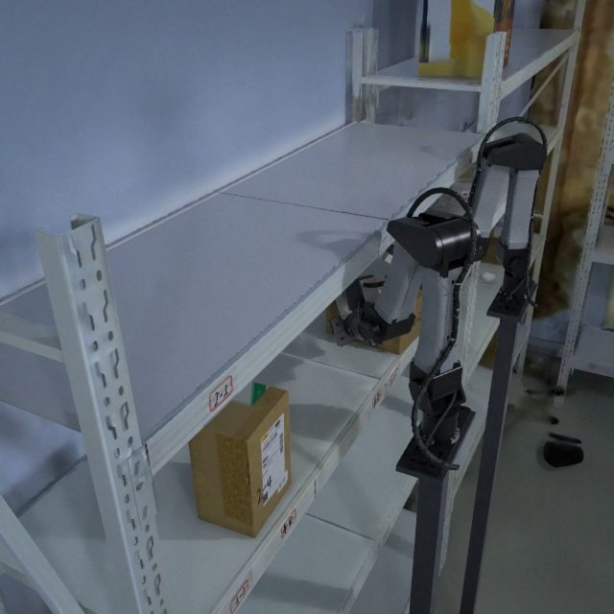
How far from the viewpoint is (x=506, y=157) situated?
145.1 centimetres

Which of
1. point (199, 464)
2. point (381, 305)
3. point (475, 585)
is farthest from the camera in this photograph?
point (475, 585)

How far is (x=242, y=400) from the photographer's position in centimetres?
99.6

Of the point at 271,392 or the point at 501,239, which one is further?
the point at 501,239

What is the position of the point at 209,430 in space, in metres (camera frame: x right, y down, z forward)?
(-0.140, 0.177, 0.935)

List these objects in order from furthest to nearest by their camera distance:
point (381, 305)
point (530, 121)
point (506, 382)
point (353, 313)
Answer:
point (506, 382) → point (530, 121) → point (353, 313) → point (381, 305)

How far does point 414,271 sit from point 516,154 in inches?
20.68

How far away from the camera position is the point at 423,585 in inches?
53.10

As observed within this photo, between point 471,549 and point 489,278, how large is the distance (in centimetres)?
118.2

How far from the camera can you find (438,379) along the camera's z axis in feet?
3.631

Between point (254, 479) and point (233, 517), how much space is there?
87mm

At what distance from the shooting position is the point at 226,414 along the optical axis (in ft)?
3.166

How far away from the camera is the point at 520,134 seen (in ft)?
4.937

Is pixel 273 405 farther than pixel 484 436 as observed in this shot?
No

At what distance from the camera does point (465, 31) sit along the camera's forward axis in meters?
1.800

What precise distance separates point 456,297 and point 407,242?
11.9 centimetres

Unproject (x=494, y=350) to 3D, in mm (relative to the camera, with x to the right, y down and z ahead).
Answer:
(917, 213, 3181)

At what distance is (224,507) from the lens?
3.274 ft

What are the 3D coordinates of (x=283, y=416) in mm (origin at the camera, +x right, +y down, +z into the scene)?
(-37, 172, 1017)

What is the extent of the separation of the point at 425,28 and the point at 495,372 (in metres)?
0.983

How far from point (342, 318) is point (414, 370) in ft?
0.885

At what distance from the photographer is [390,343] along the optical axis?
1.452m
